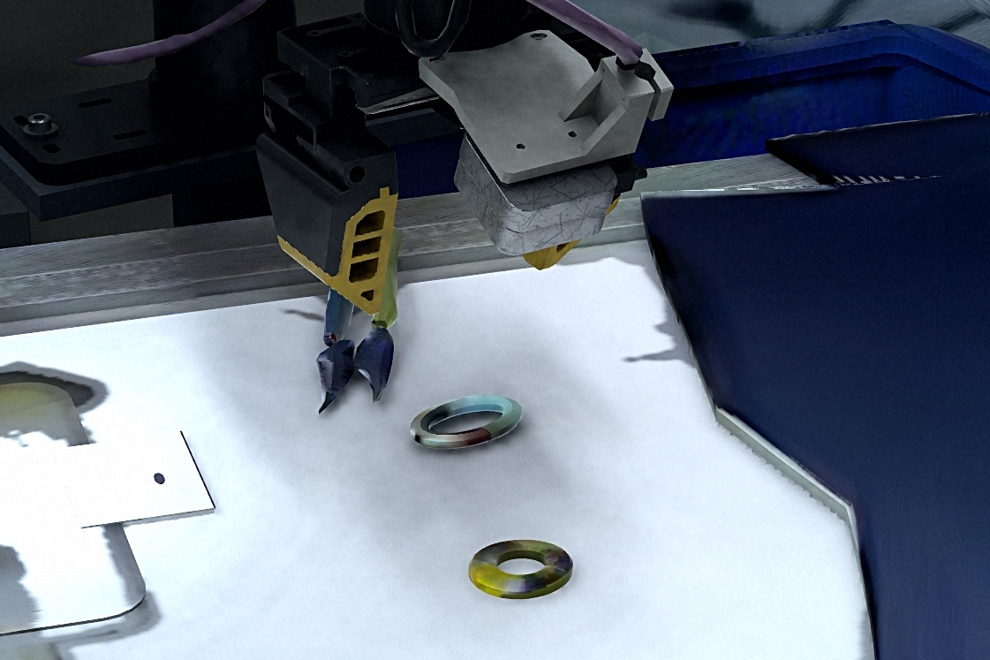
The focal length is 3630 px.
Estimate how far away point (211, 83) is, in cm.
156.1
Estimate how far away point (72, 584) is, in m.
1.237
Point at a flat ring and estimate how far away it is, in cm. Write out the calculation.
Pixel: (553, 568)
Edges: (468, 569), (573, 569)
Size in the image = 573 − 468 = 105 px
Actual size ≈ 3.6 cm
Distance from the camera = focal length × actual size ÷ size in the image = 3630 × 3.6 ÷ 105 = 124.5 cm
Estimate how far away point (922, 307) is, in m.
1.415
